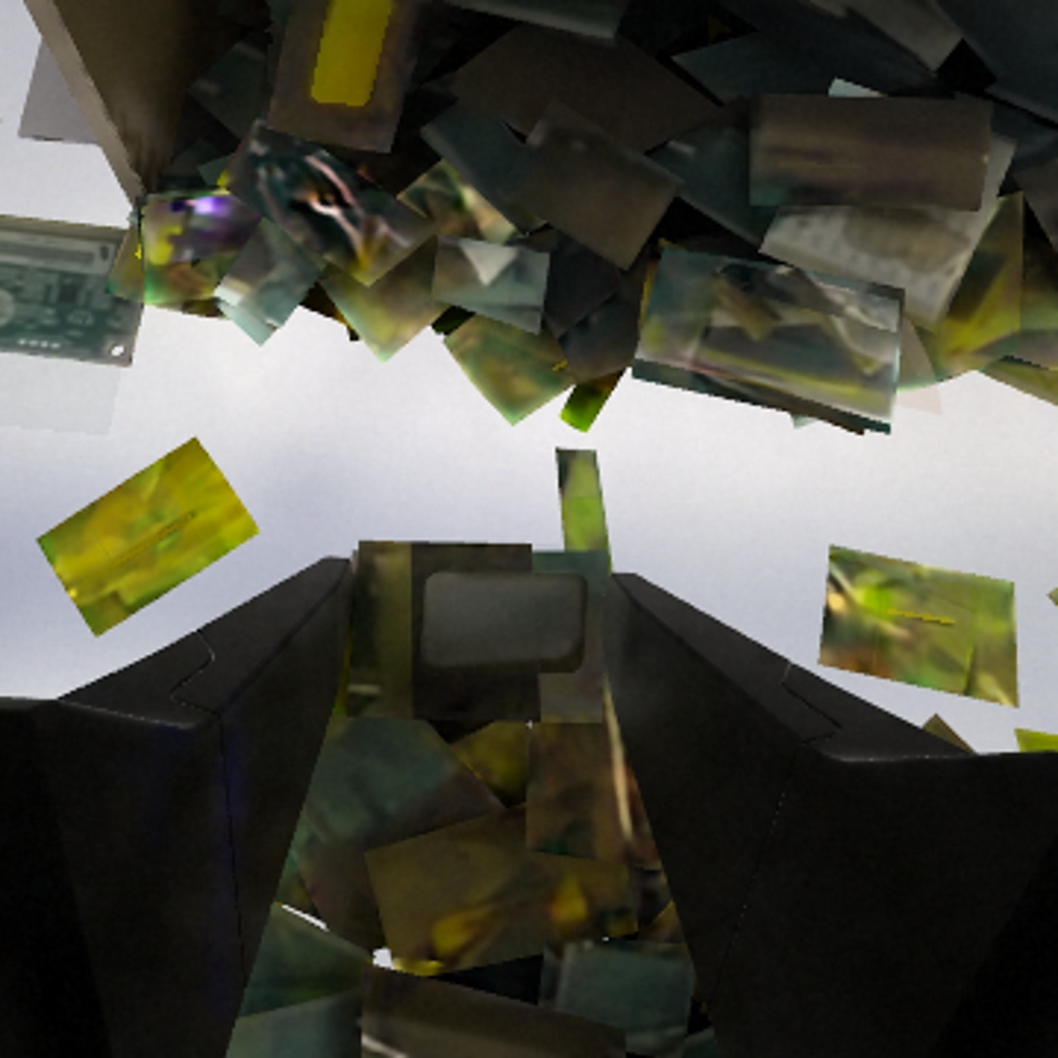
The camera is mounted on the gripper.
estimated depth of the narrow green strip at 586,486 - 15.7 cm
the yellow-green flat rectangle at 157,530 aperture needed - 2.7 cm
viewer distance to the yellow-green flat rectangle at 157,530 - 15.3 cm
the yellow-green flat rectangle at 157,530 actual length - 4.2 cm
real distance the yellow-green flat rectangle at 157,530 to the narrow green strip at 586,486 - 9.6 cm
